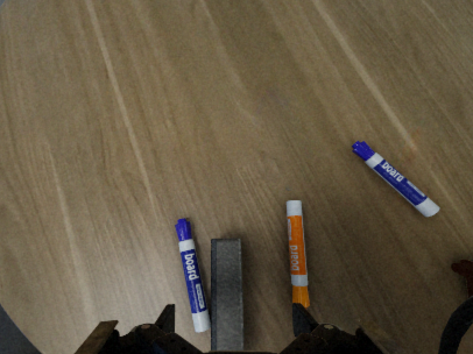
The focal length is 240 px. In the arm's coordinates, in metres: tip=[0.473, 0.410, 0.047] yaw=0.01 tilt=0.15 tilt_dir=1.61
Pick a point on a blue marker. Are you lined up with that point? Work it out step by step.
Blue marker: at (197, 288)
Spot straight below the gripper: (231, 302)
Gap right in the image ≈ -0.036 m
Gap up in the image ≈ 0.007 m
Image right, in the arm's axes = (cos(yaw), sin(yaw)) = (cos(0.01), sin(0.01)) = (1.000, 0.010)
Image up, in the arm's axes = (-sin(yaw), cos(yaw)) = (-0.010, 1.000)
Move = gap right × image right + gap up × image up = -0.036 × (1.000, 0.010) + 0.007 × (-0.010, 1.000) = (-0.036, 0.007) m
Target = tip + move = (0.473, 0.410) + (-0.036, 0.007) = (0.437, 0.417) m
Distance to move = √((-0.036)² + 0.007²) = 0.037 m
Lined up (within 0.02 m)? 0.037 ≥ 0.02, so no
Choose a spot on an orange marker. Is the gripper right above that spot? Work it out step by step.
Orange marker: at (295, 205)
Spot straight below the gripper: (231, 302)
Gap right in the image ≈ 0.077 m
Gap up in the image ≈ 0.097 m
Image right, in the arm's axes = (cos(yaw), sin(yaw)) = (cos(0.01), sin(0.01)) = (1.000, 0.010)
Image up, in the arm's axes = (-sin(yaw), cos(yaw)) = (-0.010, 1.000)
Move = gap right × image right + gap up × image up = 0.077 × (1.000, 0.010) + 0.097 × (-0.010, 1.000) = (0.076, 0.098) m
Target = tip + move = (0.473, 0.410) + (0.076, 0.098) = (0.549, 0.508) m
Distance to move = √(0.076² + 0.098²) = 0.124 m
Lined up (within 0.02 m)? 0.124 ≥ 0.02, so no
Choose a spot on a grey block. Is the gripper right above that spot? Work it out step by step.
Grey block: at (225, 328)
Spot straight below the gripper: (231, 302)
Gap right in the image ≈ -0.006 m
Gap up in the image ≈ -0.022 m
Image right, in the arm's axes = (cos(yaw), sin(yaw)) = (cos(0.01), sin(0.01)) = (1.000, 0.010)
Image up, in the arm's axes = (-sin(yaw), cos(yaw)) = (-0.010, 1.000)
Move = gap right × image right + gap up × image up = -0.006 × (1.000, 0.010) + (-0.022) × (-0.010, 1.000) = (-0.006, -0.022) m
Target = tip + move = (0.473, 0.410) + (-0.006, -0.022) = (0.467, 0.388) m
Distance to move = √((-0.006)² + (-0.022)²) = 0.023 m
Lined up (within 0.02 m)? 0.023 ≥ 0.02, so no
